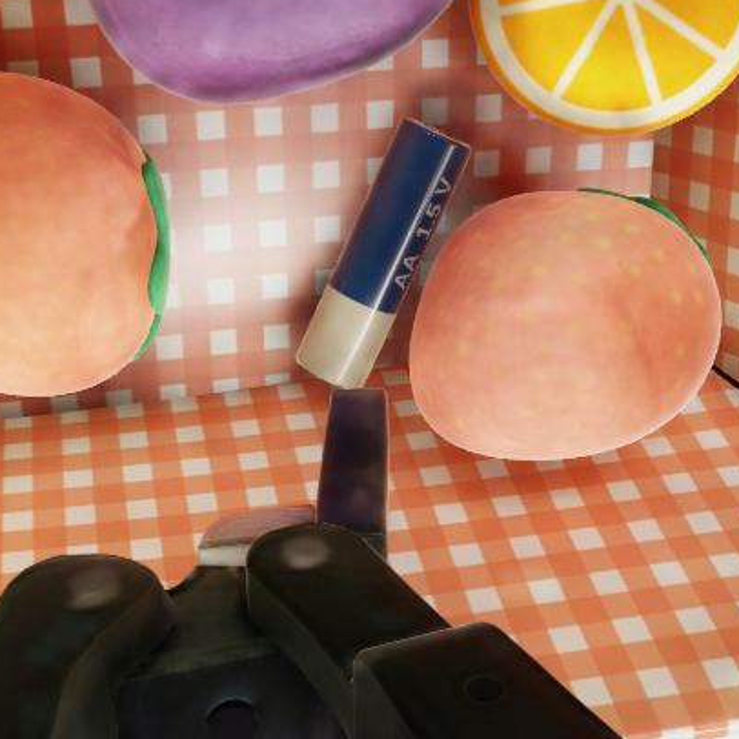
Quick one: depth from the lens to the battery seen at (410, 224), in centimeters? 24.1 cm.
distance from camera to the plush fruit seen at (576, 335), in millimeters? 199 mm.
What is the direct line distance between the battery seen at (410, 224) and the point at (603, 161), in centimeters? 4.7 cm.
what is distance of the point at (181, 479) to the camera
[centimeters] 23.8 cm.
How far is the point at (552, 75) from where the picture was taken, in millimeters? 229 mm.
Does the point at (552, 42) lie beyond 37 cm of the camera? No.
